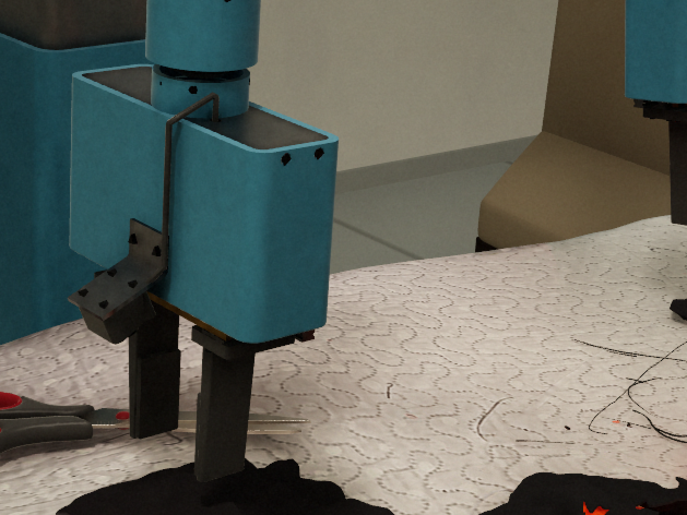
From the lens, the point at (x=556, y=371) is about 42.1 inches away.
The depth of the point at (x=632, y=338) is 44.4 inches.
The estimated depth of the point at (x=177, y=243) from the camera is 30.7 inches.
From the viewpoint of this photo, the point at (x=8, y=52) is 54.1 inches away.
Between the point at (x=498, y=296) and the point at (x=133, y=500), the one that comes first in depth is the point at (x=133, y=500).
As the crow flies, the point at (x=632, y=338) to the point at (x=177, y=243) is 17.0 inches.
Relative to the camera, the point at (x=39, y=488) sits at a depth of 34.7 inches.
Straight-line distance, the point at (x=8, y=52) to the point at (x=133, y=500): 24.6 inches.
